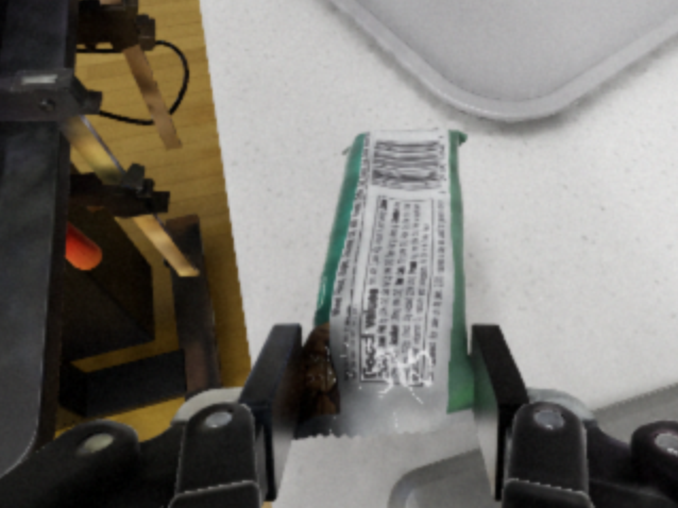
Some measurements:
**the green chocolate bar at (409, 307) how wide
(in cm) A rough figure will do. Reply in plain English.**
Something like 4 centimeters.

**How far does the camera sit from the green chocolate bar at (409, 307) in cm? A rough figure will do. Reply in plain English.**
About 14 centimeters.

